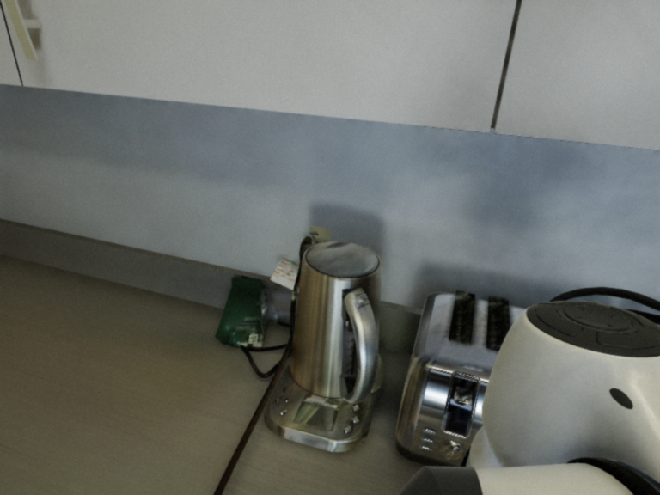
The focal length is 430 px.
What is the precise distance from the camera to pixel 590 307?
0.797 ft

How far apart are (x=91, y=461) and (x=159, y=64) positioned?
1.825ft

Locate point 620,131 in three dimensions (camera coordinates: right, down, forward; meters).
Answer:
(0.205, -0.082, 0.300)

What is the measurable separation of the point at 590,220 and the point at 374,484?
0.508m

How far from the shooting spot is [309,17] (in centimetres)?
33.5

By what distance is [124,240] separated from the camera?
996 millimetres

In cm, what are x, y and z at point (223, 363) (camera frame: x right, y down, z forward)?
(-20.2, 21.8, 80.3)

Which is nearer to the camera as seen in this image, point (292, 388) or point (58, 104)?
point (292, 388)

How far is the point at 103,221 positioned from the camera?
992 millimetres

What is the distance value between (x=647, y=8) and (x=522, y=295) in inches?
21.37

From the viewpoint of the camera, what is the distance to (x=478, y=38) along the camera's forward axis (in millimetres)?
305

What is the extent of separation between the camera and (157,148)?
0.857m

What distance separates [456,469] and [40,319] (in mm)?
974

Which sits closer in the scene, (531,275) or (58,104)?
(531,275)

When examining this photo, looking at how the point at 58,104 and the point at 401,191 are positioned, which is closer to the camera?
the point at 401,191

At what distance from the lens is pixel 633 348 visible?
0.203 meters

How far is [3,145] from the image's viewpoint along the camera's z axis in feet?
3.260
